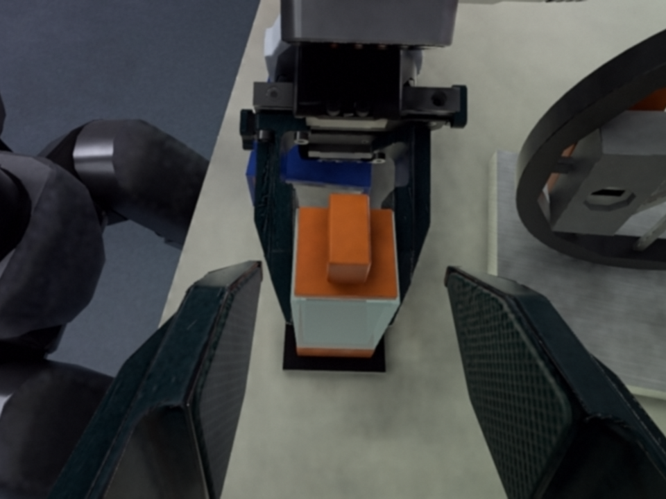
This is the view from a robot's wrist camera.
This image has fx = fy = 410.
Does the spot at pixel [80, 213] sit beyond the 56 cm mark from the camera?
no
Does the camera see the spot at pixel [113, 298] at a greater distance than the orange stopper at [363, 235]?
yes
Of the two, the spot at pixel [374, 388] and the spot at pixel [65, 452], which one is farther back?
the spot at pixel [65, 452]
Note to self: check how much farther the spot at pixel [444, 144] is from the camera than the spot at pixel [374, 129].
roughly 9.6 cm
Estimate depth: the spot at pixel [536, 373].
roughly 6.2 cm
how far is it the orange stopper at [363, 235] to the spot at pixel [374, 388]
roughly 10.2 cm
